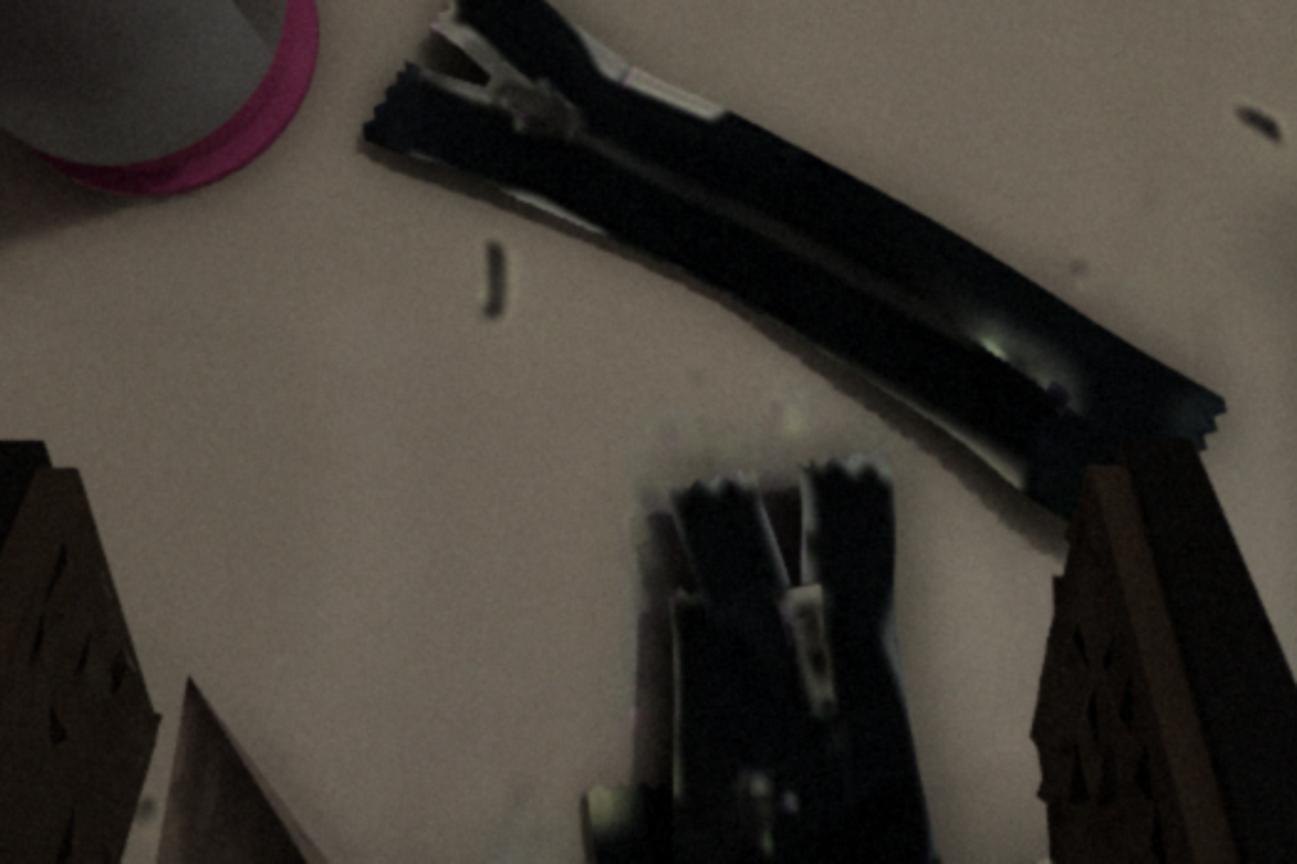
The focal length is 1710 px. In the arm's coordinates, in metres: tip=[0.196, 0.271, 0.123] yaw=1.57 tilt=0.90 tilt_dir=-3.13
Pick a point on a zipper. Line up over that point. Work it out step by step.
Zipper: at (1001, 347)
Where the gripper would land: (666, 671)
Error right in the image ≈ 0.060 m
Error up in the image ≈ 0.056 m
Image right, in the arm's axes = (cos(yaw), sin(yaw)) = (cos(1.57), sin(1.57)) = (0.001, 1.000)
Image up, in the arm's axes = (-sin(yaw), cos(yaw)) = (-1.000, 0.001)
Move = error right × image right + error up × image up = 0.060 × (0.001, 1.000) + 0.056 × (-1.000, 0.001) = (-0.056, 0.060) m
Goal = tip + move = (0.196, 0.271) + (-0.056, 0.060) = (0.140, 0.331) m
Distance to move = √((-0.056)² + 0.060²) = 0.082 m
Already lined up (within 0.02 m)? 0.082 ≥ 0.02, so no
